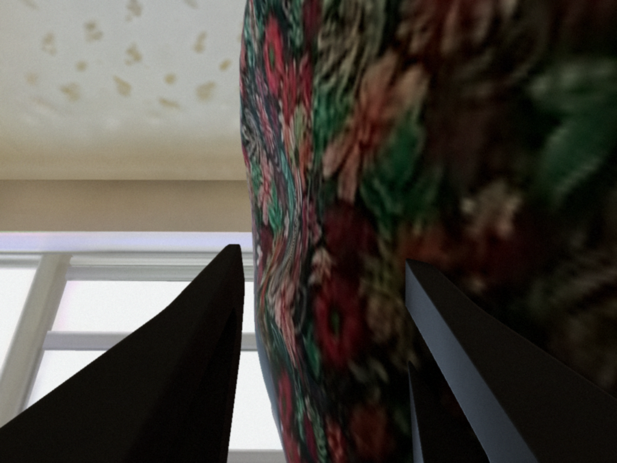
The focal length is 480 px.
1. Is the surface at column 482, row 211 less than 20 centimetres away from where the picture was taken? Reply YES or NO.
YES
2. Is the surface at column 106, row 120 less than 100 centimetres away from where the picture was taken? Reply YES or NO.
NO
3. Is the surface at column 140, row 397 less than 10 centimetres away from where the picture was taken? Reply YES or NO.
YES
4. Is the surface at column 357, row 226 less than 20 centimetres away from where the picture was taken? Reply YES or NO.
YES
